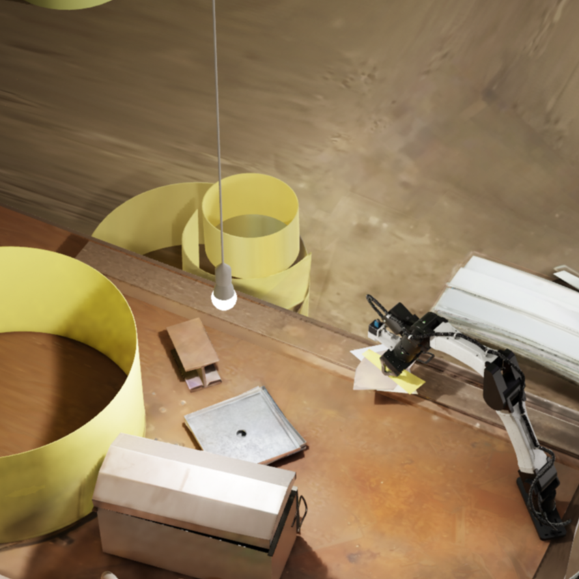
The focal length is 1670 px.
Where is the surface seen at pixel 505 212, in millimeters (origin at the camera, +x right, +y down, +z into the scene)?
(794, -282, 6129)

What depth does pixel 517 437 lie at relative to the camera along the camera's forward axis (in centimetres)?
413.6

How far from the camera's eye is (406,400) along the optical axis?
451.3 centimetres

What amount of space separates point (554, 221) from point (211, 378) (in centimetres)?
199.2

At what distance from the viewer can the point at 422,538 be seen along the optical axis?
4216 mm

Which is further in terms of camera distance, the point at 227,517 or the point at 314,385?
the point at 314,385

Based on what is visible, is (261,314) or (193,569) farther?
(261,314)

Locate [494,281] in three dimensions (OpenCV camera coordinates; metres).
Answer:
(0.705, -0.027, 5.751)

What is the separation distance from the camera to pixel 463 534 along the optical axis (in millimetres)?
4225

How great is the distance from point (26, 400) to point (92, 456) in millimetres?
462

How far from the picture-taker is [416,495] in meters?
4.310

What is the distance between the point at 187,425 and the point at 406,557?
695mm

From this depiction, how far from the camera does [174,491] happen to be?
3.988 m

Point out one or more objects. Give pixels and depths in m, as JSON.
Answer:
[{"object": "rusty girder offcut", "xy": [201, 368], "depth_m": 4.496}, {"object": "silver metal plate", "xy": [251, 408], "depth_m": 4.475}, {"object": "metal tool box", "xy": [231, 529], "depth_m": 3.941}]

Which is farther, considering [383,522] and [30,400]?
[30,400]

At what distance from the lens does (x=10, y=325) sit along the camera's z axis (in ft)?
15.379

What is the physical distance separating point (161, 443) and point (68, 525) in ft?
1.173

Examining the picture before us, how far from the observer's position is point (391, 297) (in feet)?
19.040
